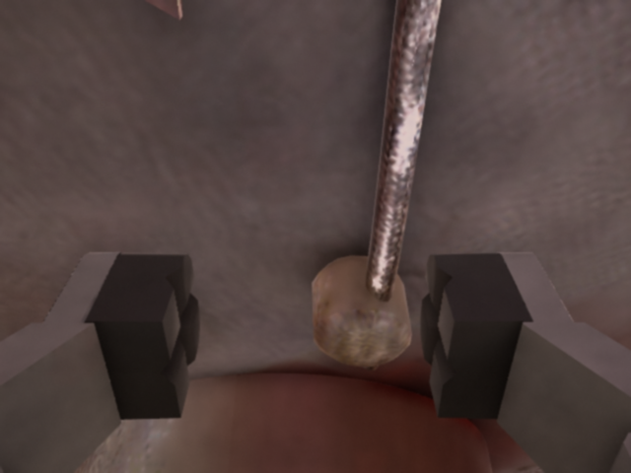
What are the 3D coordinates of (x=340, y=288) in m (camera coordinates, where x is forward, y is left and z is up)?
(0.098, -0.004, -0.009)

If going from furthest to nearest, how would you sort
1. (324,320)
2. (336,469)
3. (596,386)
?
(336,469)
(324,320)
(596,386)

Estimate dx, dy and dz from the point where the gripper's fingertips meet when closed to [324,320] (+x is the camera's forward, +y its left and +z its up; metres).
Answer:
(0.007, -0.002, -0.007)

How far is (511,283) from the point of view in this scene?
0.076 meters

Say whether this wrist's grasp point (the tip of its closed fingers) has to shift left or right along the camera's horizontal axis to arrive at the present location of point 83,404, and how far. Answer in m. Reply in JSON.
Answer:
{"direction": "left", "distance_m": 0.028}

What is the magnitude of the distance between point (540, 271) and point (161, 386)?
0.053m

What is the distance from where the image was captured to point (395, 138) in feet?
0.246

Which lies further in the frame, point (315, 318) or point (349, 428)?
point (349, 428)

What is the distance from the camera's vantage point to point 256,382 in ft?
0.448

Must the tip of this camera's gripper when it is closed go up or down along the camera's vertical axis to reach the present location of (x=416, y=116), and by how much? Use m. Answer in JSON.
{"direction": "up", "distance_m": 0.022}

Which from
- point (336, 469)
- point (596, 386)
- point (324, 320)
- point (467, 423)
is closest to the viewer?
point (596, 386)

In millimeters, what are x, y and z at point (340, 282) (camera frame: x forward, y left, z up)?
(99, -4, -8)

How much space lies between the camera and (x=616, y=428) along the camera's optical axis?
6.1cm

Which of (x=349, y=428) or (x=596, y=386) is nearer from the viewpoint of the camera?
(x=596, y=386)

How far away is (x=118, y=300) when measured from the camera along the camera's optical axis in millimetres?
73

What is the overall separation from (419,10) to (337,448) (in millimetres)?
97

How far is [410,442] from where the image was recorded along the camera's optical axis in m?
0.135

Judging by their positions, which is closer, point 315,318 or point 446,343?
point 446,343

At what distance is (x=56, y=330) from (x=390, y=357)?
0.056 meters

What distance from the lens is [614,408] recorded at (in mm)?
60

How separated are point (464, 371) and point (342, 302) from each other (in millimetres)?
27

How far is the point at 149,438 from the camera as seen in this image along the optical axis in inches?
5.34

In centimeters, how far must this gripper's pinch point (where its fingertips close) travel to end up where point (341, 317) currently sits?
1.0

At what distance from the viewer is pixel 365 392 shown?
0.139 metres

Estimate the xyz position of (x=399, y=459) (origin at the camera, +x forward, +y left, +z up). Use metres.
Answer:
(0.131, -0.019, -0.051)

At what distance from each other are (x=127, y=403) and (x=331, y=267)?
4.1 centimetres
